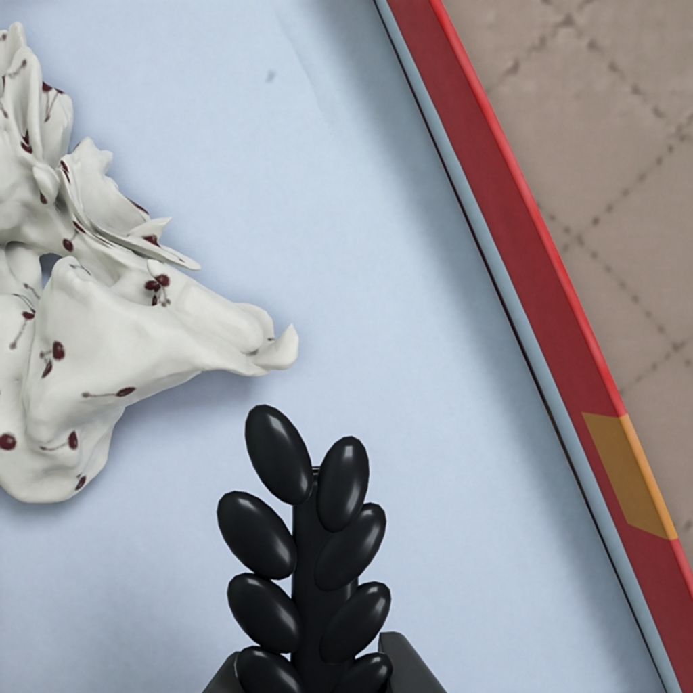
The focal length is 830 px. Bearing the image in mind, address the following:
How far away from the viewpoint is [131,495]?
0.583ft

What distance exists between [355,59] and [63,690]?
14.8cm

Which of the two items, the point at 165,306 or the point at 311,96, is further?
the point at 311,96

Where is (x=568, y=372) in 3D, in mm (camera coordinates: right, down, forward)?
(43, 5, 162)

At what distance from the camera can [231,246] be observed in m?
0.173

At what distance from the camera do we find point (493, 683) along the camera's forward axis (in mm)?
185

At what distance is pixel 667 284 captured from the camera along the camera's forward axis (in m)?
0.184

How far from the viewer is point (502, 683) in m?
0.185

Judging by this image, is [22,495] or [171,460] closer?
[22,495]

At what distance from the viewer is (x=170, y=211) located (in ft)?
0.564

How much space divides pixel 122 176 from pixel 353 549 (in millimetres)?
112

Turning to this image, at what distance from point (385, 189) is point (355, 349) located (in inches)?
1.34

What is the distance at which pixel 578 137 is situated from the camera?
0.593 feet

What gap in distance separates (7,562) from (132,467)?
0.111ft

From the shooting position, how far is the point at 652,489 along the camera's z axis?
0.499 feet

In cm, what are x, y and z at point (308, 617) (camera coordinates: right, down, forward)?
(-0.4, 2.9, 8.8)

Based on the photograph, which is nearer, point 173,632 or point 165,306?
point 165,306
